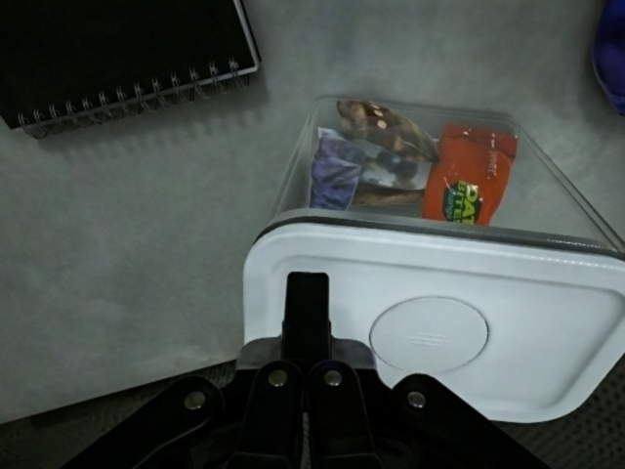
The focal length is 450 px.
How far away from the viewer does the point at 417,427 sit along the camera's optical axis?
9.4 cm

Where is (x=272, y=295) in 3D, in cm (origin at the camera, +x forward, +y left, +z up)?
(18.4, 1.6, -2.5)

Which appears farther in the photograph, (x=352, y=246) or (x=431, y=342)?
(x=431, y=342)

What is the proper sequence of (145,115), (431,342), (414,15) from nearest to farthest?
(431,342), (414,15), (145,115)

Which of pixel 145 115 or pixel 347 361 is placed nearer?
pixel 347 361

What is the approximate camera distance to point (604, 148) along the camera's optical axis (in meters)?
0.302

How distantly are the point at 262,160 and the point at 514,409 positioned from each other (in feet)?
0.734

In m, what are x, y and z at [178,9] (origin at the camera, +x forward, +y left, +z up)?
(0.249, 0.075, 0.126)

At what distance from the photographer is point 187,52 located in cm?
26.4

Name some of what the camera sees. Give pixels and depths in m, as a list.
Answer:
- brown packet (363,108): 0.271 m
- black notebook (151,43): 0.262 m
- clear container (366,166): 0.209 m

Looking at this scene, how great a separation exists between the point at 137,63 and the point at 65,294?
26.9 cm

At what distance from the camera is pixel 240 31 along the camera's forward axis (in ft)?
0.835

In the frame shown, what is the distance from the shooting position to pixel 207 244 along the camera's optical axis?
15.08 inches

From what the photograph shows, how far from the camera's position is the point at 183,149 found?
32.9 centimetres

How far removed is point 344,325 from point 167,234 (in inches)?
9.19

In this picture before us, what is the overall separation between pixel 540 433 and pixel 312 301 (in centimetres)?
63.6

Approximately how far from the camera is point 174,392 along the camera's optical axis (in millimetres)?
101

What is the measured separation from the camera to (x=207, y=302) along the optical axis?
0.428 m
